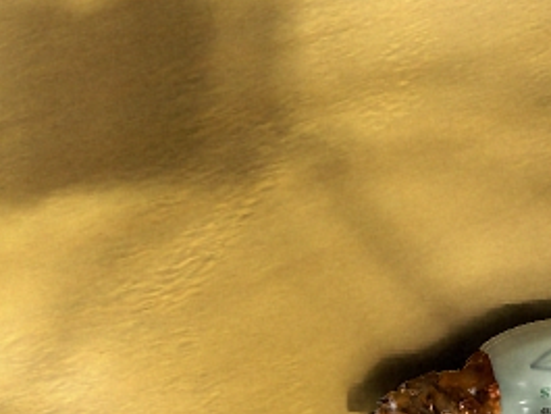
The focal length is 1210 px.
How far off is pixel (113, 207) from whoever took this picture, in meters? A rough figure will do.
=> 0.19 m
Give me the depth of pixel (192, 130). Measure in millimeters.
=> 186 mm
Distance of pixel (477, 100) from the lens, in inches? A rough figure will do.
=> 7 in
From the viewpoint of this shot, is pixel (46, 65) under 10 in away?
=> Yes
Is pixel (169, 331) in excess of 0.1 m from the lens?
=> Yes
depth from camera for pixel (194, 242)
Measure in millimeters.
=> 194 mm
